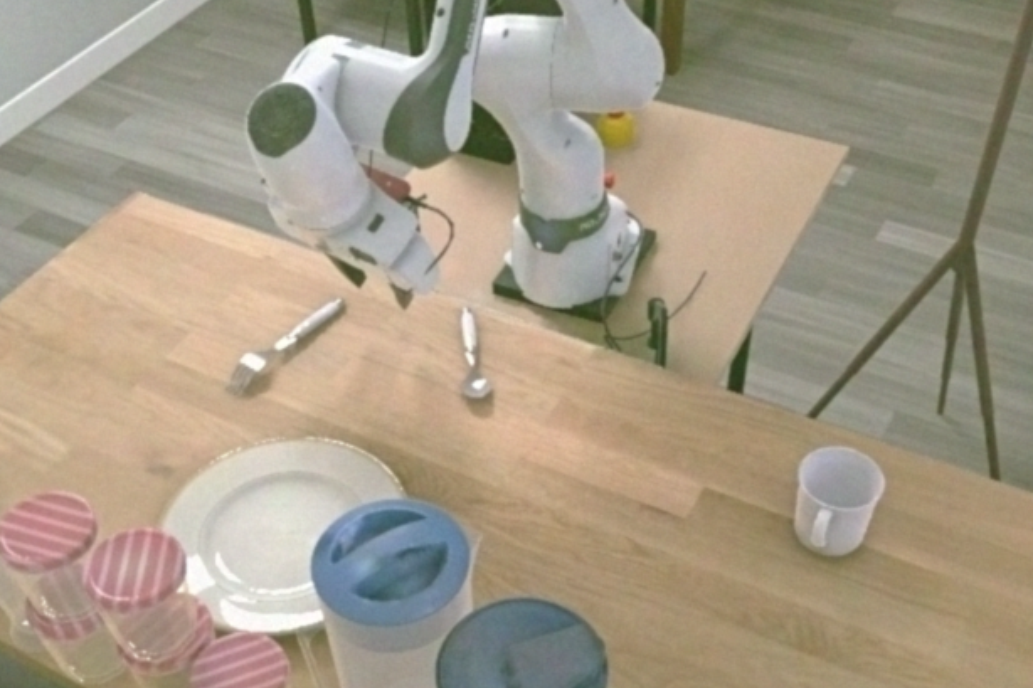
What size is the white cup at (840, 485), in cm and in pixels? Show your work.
True span ≈ 10.8 cm
Endpoints: (836, 555), (843, 447)
Span in the image = sqrt((843 - 836)^2 + (555 - 447)^2) = 108 px
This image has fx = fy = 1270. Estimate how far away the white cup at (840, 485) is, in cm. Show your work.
Distance from the camera = focal length * true span / span in the image = 1270 * 10.8 / 108 = 127.0 cm
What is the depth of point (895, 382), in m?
2.776
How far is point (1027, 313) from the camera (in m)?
2.934
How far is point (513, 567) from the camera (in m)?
1.282
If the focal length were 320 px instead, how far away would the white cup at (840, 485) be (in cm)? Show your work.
Distance from the camera = focal length * true span / span in the image = 320 * 10.8 / 108 = 32.0 cm
